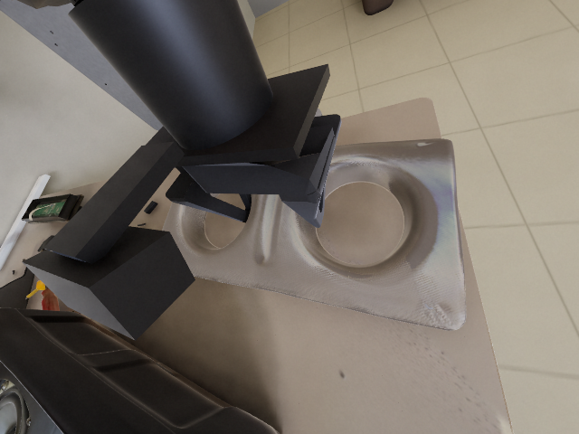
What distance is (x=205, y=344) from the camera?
23.3cm

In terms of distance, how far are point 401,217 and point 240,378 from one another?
21.6 centimetres

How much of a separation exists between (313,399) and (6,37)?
1.093m

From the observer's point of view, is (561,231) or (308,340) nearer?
(308,340)

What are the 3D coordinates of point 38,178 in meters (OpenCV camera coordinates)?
(-0.700, -0.107, 0.605)

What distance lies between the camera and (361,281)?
13.8 cm

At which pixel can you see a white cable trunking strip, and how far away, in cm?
(15,232), 53.2 cm

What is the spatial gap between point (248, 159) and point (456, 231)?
12.1cm

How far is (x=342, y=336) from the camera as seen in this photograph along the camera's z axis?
0.611 feet

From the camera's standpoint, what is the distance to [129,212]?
69 millimetres

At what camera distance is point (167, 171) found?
80mm

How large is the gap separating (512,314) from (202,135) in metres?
1.043

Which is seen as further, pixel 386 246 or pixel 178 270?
pixel 386 246

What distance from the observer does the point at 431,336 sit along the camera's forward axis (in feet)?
0.536

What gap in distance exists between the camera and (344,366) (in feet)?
0.583

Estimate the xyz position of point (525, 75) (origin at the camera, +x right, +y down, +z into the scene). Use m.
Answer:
(1.055, -0.634, 0.971)

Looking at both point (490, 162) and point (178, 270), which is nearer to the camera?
point (178, 270)

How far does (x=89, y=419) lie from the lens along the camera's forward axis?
11.1 centimetres
